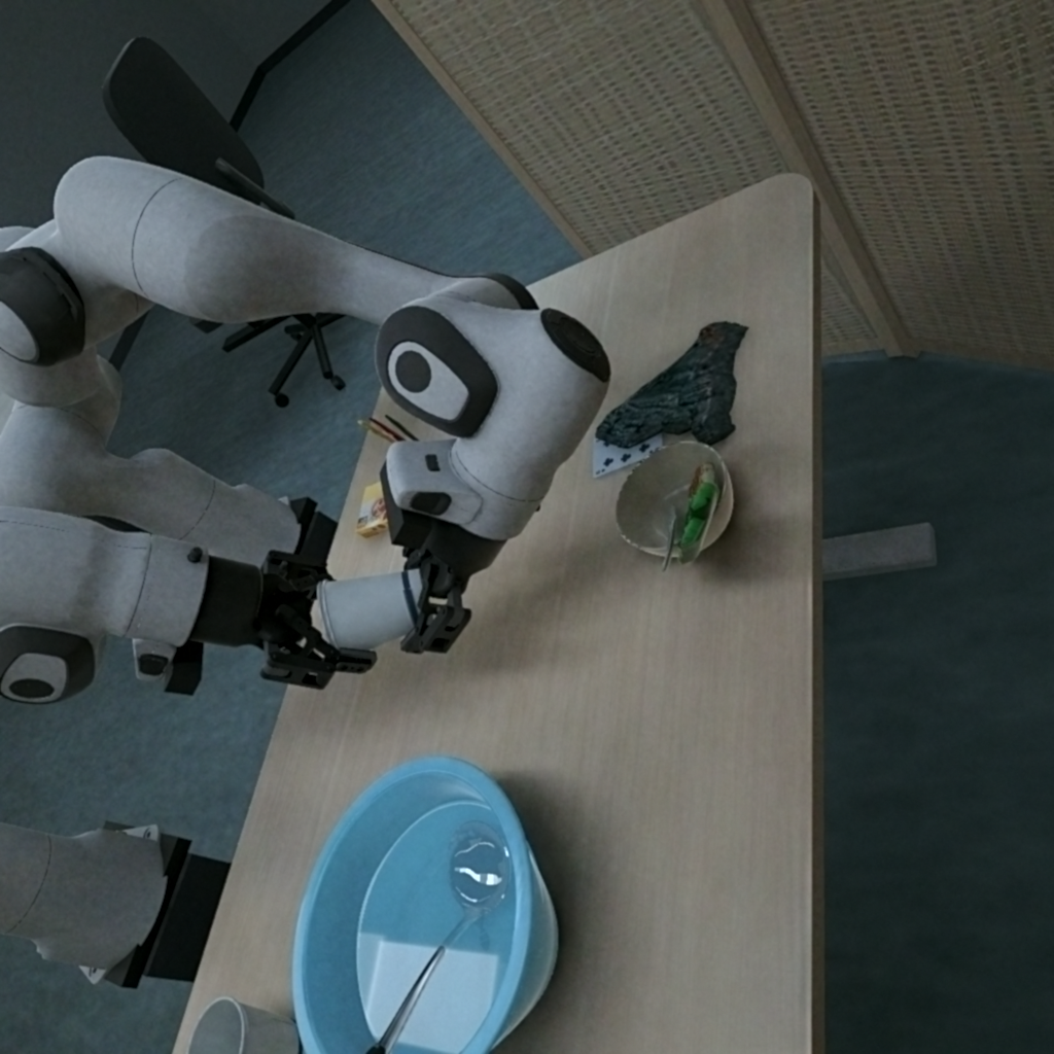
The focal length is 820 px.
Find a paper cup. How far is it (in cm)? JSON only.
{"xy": [361, 627], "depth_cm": 74.3}
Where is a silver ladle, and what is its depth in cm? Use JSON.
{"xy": [400, 1018], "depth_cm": 63.8}
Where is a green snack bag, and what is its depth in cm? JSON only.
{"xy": [695, 520], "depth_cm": 63.7}
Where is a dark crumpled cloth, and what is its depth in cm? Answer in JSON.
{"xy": [698, 375], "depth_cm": 86.3}
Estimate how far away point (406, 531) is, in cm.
65.4
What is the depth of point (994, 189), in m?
1.102
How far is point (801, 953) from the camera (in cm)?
56.0
